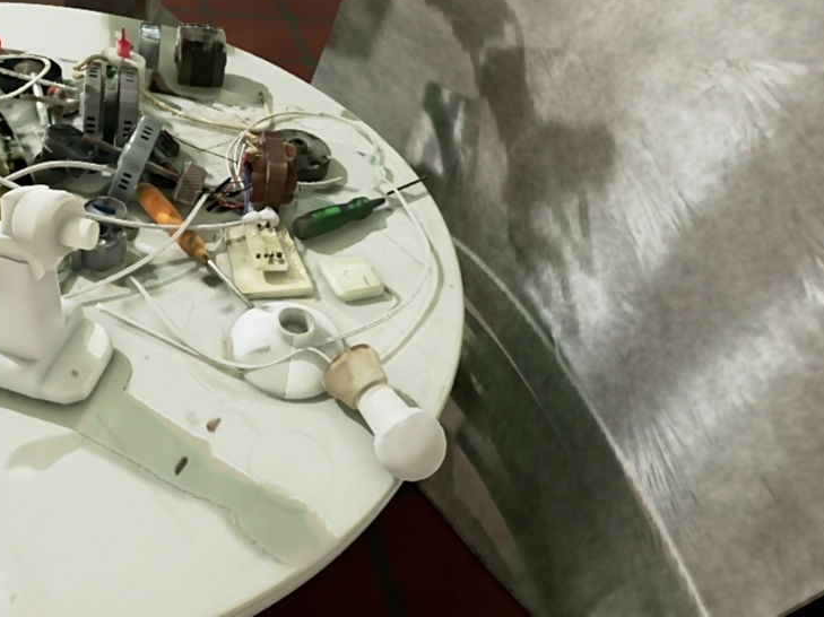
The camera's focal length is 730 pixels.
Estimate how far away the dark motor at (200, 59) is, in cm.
97.3
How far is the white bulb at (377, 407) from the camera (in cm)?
61.9
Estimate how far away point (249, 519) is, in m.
0.573
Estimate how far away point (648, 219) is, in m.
0.913
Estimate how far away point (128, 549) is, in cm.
53.7
